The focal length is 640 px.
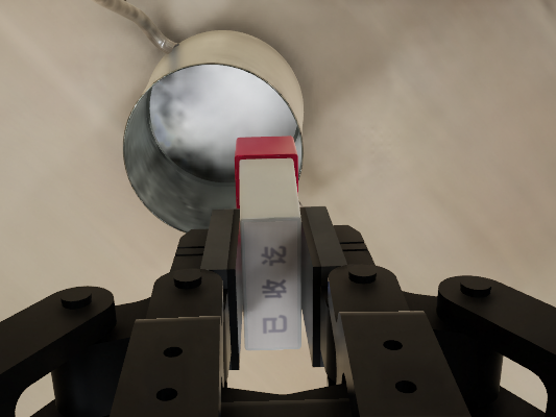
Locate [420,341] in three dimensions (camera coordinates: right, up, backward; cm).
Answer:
(1.9, -1.7, -8.4)

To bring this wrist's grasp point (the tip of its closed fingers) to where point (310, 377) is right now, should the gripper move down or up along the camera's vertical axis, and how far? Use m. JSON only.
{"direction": "down", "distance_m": 0.081}

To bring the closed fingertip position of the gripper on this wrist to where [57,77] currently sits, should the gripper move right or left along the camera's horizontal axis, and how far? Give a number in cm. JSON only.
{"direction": "left", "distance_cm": 9.9}

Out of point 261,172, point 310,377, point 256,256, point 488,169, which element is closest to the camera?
point 256,256

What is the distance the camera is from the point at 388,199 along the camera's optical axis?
0.316 m

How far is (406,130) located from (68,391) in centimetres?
23.1

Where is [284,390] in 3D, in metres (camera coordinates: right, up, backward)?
(0.003, -0.100, -0.352)

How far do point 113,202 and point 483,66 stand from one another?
0.611 feet

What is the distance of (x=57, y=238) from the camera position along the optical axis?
0.318 metres

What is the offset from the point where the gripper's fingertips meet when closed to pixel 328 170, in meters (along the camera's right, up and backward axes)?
(0.026, 0.030, -0.158)

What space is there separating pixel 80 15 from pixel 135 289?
136mm

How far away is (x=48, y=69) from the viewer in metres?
0.290

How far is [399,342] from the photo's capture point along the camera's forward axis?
8.4 cm

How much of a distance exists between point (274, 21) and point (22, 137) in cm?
13.0

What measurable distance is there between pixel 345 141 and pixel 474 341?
20.8 cm

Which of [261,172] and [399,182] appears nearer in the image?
[261,172]

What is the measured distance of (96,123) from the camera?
299 mm

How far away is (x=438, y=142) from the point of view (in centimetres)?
30.7

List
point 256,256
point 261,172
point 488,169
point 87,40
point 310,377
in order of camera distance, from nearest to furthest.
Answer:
point 256,256, point 261,172, point 87,40, point 488,169, point 310,377

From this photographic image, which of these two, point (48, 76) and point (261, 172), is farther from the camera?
point (48, 76)

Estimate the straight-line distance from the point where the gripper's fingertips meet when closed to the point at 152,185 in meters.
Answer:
0.114

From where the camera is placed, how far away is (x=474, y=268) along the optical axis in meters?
0.330

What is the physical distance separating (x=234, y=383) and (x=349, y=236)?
0.743 feet

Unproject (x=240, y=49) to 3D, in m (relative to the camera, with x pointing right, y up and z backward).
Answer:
(-0.015, 0.062, -0.249)

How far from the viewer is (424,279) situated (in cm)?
33.1

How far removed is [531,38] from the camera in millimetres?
292

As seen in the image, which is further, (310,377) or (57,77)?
(310,377)
